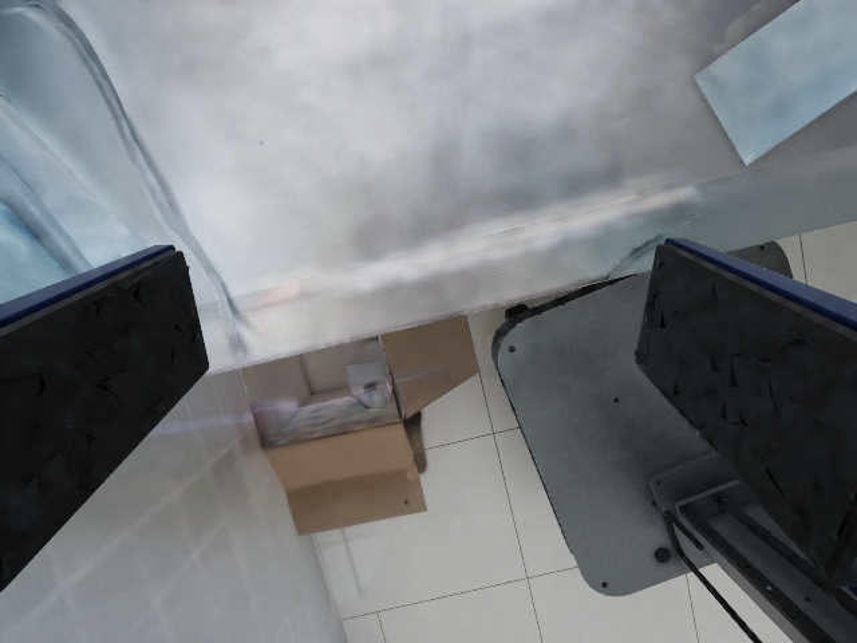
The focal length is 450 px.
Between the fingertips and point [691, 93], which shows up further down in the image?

In the image, the fingertips appear further down.

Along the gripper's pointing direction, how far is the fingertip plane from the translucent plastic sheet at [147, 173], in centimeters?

The translucent plastic sheet at [147, 173] is 14.2 cm ahead.

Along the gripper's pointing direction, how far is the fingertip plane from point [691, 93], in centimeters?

Point [691, 93] is 15.5 cm ahead.

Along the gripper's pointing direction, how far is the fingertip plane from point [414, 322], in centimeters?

Point [414, 322] is 12.2 cm ahead.

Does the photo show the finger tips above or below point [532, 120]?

In the photo, the finger tips are below point [532, 120].

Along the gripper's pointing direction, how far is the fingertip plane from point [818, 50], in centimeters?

Point [818, 50] is 15.7 cm ahead.

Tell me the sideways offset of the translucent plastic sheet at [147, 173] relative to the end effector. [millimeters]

Approximately 133 mm to the left.

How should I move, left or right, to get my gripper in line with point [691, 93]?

Easy: right.

